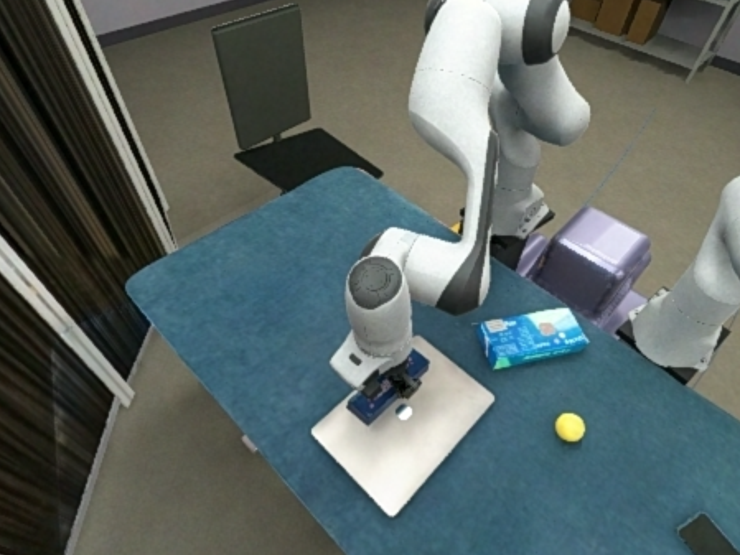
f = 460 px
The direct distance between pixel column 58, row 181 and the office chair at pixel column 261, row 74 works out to 0.783 m.
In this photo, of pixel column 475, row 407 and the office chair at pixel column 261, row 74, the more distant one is the office chair at pixel column 261, row 74.
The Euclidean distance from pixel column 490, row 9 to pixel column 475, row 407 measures 0.668 m.
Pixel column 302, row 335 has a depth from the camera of 0.999 m.
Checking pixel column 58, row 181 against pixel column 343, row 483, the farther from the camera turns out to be pixel column 58, row 181.
